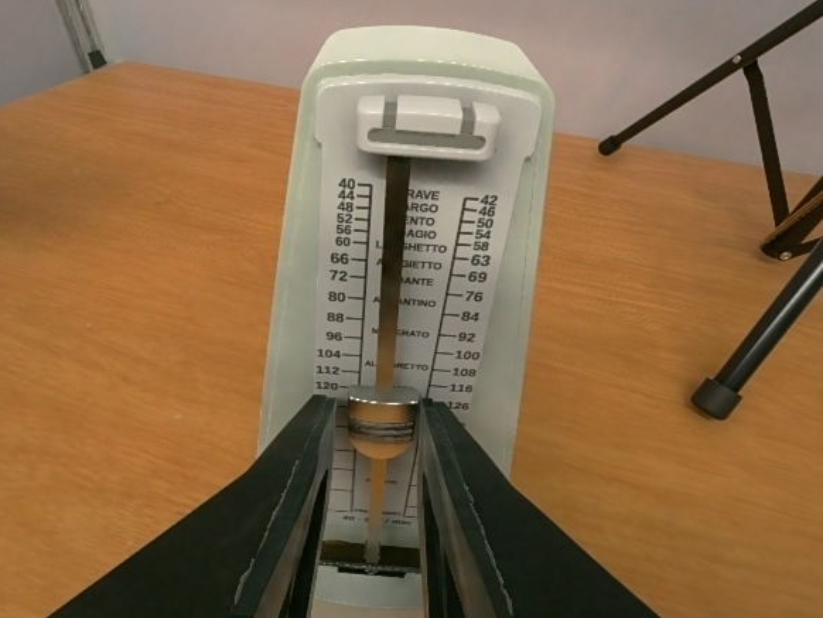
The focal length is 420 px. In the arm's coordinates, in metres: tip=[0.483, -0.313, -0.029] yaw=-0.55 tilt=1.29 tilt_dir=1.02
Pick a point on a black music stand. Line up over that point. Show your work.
Black music stand: pixel (789, 299)
Where the gripper would land: (376, 434)
Error right in the picture ≈ 0.217 m
Error up in the picture ≈ 0.120 m
Picture right, in the arm's axes = (cos(yaw), sin(yaw)) = (cos(-0.55), sin(-0.55)) = (0.853, -0.523)
Picture up, in the arm's axes = (-sin(yaw), cos(yaw)) = (0.523, 0.853)
Move = error right * picture right + error up * picture up = 0.217 * (0.853, -0.523) + 0.120 * (0.523, 0.853) = (0.248, -0.011) m
Target = tip + move = (0.483, -0.313) + (0.248, -0.011) = (0.731, -0.324) m
Length of the move = sqrt(0.248^2 + (-0.011)^2) = 0.248 m
Lined up already (within 0.02 m)? 0.248 >= 0.02, so no
